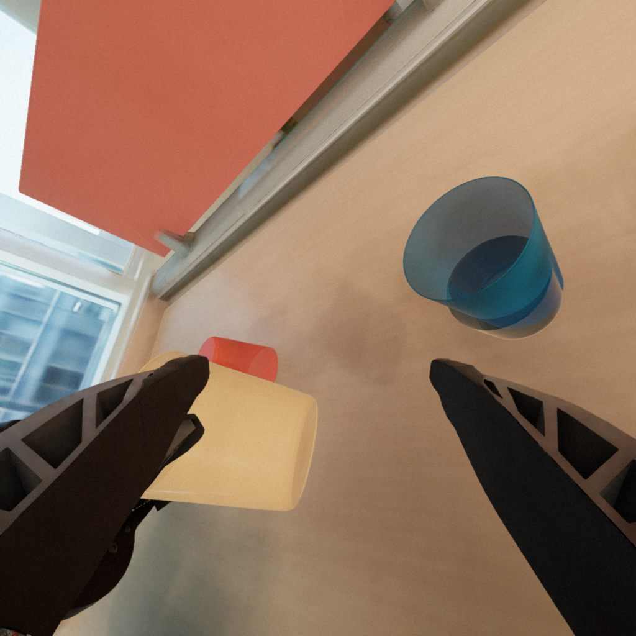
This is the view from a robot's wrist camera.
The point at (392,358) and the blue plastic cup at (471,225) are 0.130 m apart.
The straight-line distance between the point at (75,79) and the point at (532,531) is 0.696 m.
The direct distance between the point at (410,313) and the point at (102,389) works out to 0.267 m.
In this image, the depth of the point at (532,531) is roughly 0.068 m.
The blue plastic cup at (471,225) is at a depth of 0.236 m.
